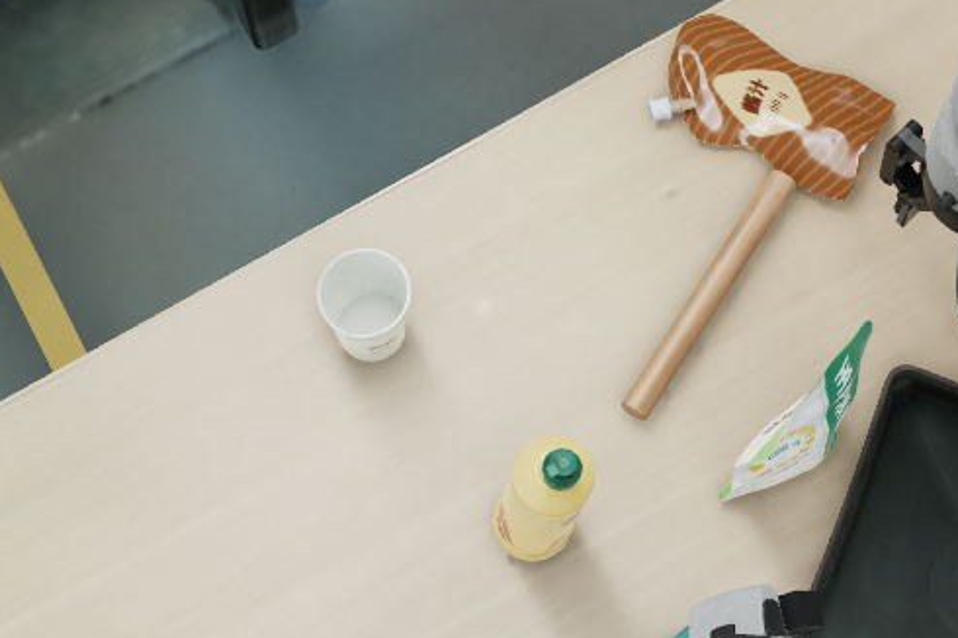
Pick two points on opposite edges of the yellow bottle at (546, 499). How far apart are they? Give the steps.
True size: about 5.9 cm
Edges: (508, 481), (577, 514)
Size in the image = sqrt((577 - 508)^2 + (514 - 481)^2) = 76 px
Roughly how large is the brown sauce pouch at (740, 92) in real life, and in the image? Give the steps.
True size: about 18.5 cm
Edges: (670, 58), (863, 151)
Size in the image = sqrt((863 - 670)^2 + (151 - 58)^2) = 214 px
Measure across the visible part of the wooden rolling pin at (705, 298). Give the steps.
True size: about 24.5 cm
Edges: (631, 415), (786, 174)
Size in the image = sqrt((786 - 631)^2 + (415 - 174)^2) = 287 px
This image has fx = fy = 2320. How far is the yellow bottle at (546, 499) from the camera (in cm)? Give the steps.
Distance = focal length * true size / size in the image = 2320 * 5.9 / 76 = 180.1 cm
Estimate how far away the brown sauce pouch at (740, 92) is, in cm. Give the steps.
Distance = focal length * true size / size in the image = 2320 * 18.5 / 214 = 200.6 cm
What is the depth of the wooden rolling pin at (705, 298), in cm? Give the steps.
Distance = focal length * true size / size in the image = 2320 * 24.5 / 287 = 198.0 cm
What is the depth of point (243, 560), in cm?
190.5
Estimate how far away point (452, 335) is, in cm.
193.9
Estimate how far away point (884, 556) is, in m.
1.901
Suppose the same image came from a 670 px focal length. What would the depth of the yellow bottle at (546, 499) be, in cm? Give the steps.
Distance = focal length * true size / size in the image = 670 * 5.9 / 76 = 52.0 cm
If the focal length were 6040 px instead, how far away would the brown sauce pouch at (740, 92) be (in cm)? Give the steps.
Distance = focal length * true size / size in the image = 6040 * 18.5 / 214 = 522.1 cm
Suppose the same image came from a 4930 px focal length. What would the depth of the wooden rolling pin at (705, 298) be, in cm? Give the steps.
Distance = focal length * true size / size in the image = 4930 * 24.5 / 287 = 420.9 cm
